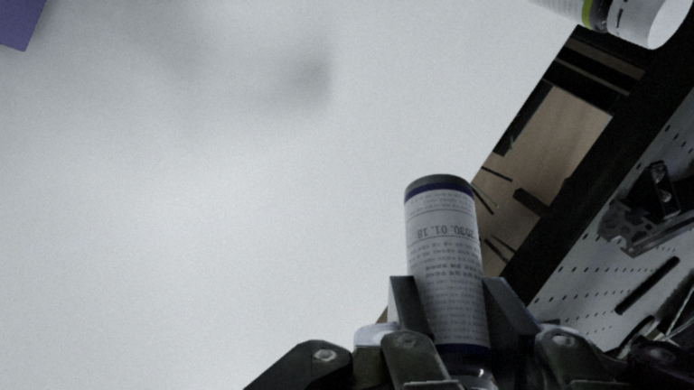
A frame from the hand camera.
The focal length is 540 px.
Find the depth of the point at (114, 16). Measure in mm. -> 138 mm
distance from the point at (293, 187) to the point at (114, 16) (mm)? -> 97 mm
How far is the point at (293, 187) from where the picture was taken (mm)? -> 216 mm
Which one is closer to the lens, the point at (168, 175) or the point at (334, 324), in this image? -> The point at (168, 175)
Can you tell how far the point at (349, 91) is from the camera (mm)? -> 205 mm
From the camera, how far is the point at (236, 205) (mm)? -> 203 mm
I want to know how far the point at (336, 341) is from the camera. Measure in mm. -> 314 mm
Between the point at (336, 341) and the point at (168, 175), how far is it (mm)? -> 174 mm
